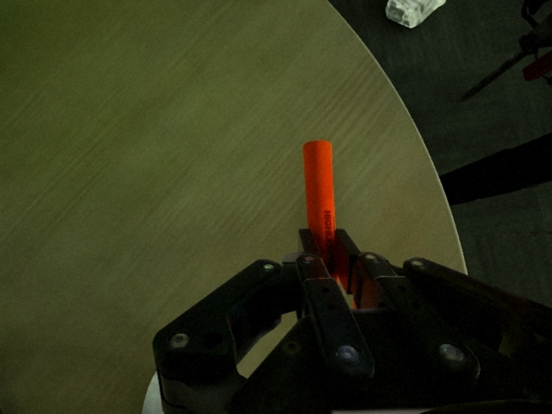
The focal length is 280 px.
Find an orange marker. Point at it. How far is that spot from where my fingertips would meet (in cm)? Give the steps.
Where the fingertips would meet: pixel (320, 242), depth ≈ 17.1 cm
Orange marker: pixel (315, 159), depth ≈ 16.8 cm
Forward = object depth - fingertip depth = 16.8 - 17.1 = -0.3 cm
Right of the fingertips ≈ -0.4 cm
Down from the fingertips ≈ -5.0 cm
Distance = √(forward² + right² + down²) = √((-0.3)² + (-0.4)² + (-5.0)²) = 5.0 cm
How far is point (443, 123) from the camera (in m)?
1.013
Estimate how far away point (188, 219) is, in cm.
22.1
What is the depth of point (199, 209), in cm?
22.2
